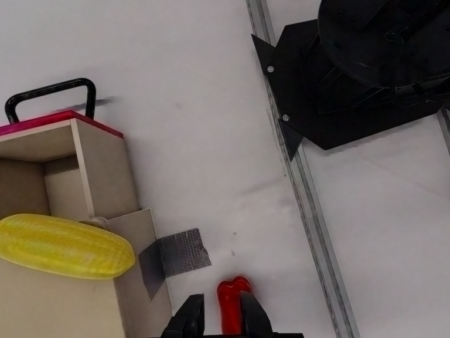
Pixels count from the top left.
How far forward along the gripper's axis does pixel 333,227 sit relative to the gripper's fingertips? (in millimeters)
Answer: Roughly 95 mm.
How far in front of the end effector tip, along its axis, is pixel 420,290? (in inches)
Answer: Roughly 3.8 in.
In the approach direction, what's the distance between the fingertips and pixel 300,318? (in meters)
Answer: Roughly 0.098 m.
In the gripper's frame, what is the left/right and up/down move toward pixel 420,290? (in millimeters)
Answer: Right 250 mm; down 32 mm.
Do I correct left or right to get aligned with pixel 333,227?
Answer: Right.
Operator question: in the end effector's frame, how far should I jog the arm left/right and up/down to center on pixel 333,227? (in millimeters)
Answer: Right 143 mm; up 46 mm.
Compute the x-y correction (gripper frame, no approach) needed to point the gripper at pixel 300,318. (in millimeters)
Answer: Right 97 mm; down 65 mm.
